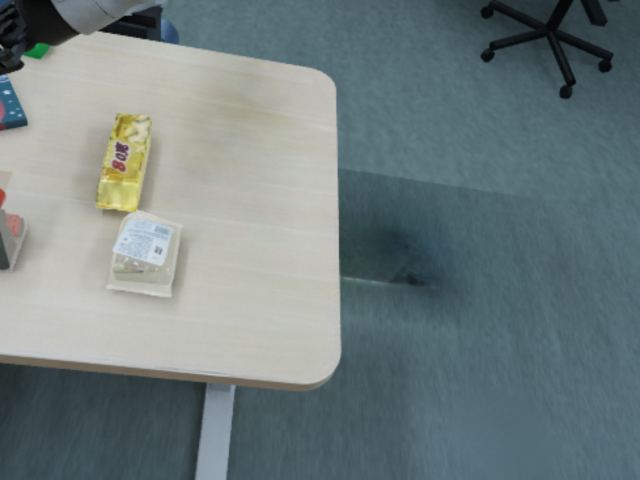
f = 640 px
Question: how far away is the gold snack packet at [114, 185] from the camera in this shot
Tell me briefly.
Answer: I'd estimate 0.941 meters.

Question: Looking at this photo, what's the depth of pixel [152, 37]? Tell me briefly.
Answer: 1.338 meters or so.

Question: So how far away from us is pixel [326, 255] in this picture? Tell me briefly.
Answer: About 0.998 meters from the camera.

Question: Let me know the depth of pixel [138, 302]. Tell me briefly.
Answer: Depth: 0.878 meters.

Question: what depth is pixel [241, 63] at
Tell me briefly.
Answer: I'd estimate 1.258 meters.

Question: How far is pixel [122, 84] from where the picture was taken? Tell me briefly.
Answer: Estimated at 1.150 meters.

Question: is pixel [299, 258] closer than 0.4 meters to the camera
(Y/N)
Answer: N

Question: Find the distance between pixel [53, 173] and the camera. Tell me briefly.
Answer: 0.990 meters from the camera.

